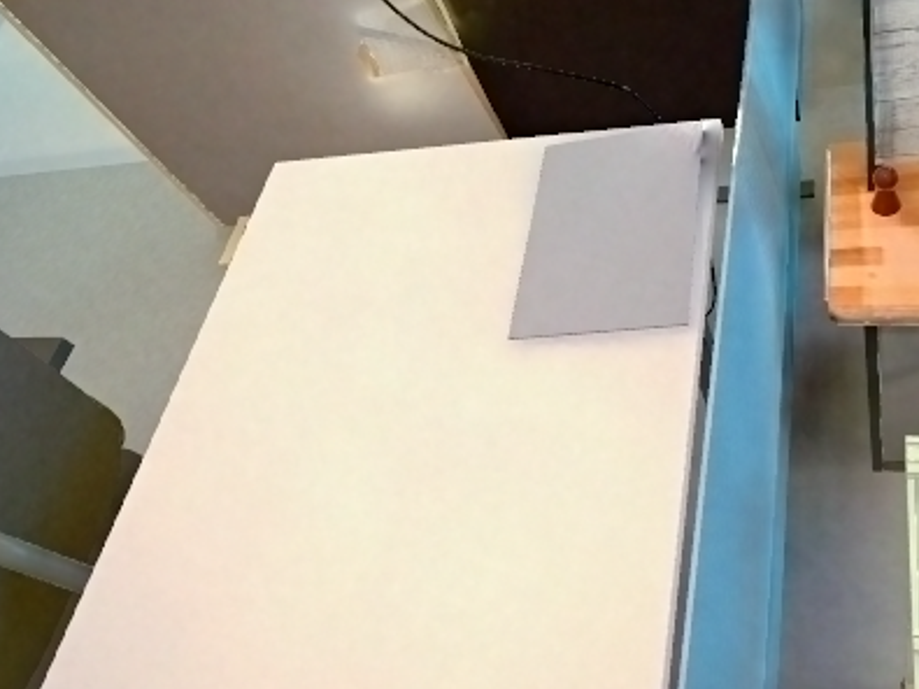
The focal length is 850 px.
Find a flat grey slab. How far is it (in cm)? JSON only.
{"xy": [575, 266], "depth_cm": 101.5}
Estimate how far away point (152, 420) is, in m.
2.123
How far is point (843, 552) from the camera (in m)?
1.422
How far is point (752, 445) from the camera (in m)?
0.952
